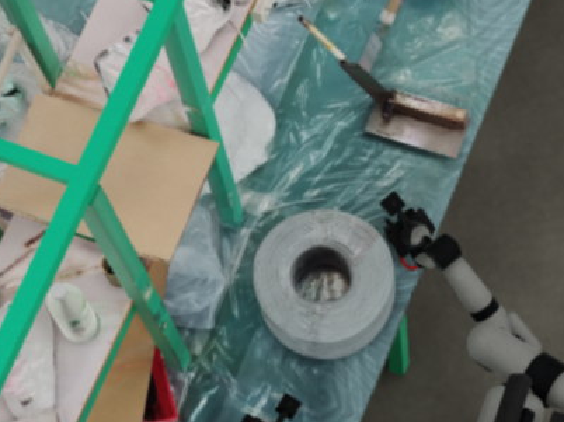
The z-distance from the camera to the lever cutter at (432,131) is 14 ft.
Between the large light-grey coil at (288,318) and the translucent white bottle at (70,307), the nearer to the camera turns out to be the translucent white bottle.
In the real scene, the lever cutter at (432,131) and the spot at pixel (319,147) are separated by 1 ft, point to point.
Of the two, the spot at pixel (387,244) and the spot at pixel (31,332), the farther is the spot at pixel (387,244).
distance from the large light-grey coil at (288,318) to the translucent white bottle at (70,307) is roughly 2 ft
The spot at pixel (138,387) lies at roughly 13 ft from the camera.
